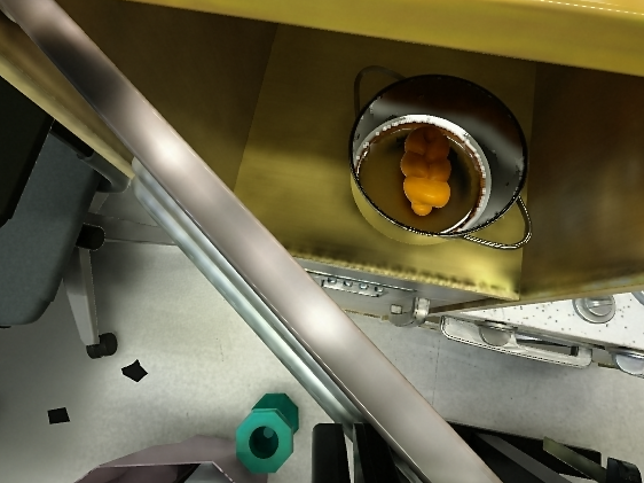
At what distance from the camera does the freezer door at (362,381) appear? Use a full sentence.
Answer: From where the picture was taken, the freezer door at (362,381) is about 5.7 centimetres away.
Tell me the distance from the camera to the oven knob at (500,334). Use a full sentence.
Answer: From where the picture was taken, the oven knob at (500,334) is about 51.9 centimetres away.
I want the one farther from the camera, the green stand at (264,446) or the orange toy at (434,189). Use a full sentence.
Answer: In terms of distance to the camera, between the green stand at (264,446) and the orange toy at (434,189) the larger belongs to the green stand.
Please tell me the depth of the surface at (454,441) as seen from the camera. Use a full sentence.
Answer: Looking through the camera, the surface at (454,441) is about 5.5 centimetres away.
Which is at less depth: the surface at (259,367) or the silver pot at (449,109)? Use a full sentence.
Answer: Between the surface at (259,367) and the silver pot at (449,109), the one that comes first in depth is the silver pot at (449,109).
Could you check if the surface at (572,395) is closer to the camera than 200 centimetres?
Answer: yes
